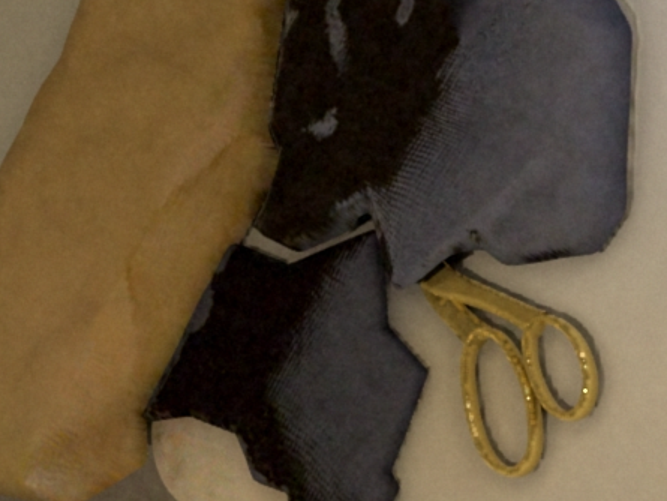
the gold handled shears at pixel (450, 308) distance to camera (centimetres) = 141
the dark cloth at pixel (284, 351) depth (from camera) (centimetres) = 147
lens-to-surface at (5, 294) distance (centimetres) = 156
